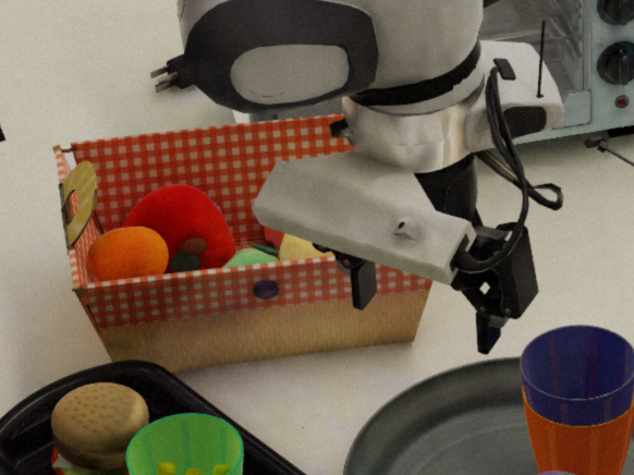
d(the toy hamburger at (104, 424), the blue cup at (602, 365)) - 1.1 feet
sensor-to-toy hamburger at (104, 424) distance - 6.4 feet
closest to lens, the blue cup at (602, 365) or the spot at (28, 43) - The blue cup at (602, 365)
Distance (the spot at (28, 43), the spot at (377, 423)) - 2.1 feet
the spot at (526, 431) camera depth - 6.6 feet
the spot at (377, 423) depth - 6.5 feet
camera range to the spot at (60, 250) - 7.3 feet
